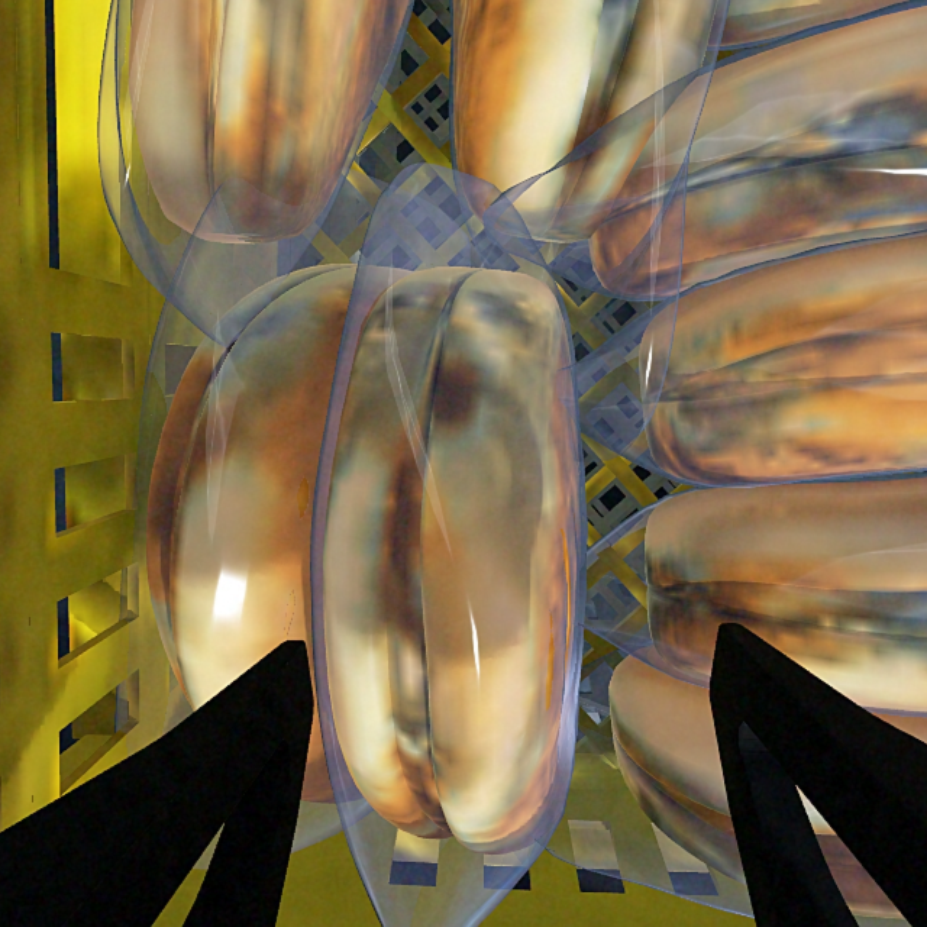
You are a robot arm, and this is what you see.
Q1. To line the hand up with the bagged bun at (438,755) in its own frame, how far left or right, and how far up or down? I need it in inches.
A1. Left: 0.5 inches, then down: 1.5 inches.

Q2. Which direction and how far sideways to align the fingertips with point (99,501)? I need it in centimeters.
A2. Left: 9.3 centimeters.

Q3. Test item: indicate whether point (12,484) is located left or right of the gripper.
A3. Left.

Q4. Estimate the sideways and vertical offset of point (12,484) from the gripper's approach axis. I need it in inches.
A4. Left: 3.3 inches, then up: 0.7 inches.

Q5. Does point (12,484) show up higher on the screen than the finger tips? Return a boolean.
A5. True.

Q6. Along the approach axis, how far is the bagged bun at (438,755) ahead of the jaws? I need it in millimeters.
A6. 17 millimeters.

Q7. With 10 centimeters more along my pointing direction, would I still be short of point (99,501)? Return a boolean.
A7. False

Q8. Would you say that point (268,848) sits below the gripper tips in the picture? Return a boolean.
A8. True.

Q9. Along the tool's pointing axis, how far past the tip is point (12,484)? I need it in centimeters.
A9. 2.3 centimeters.

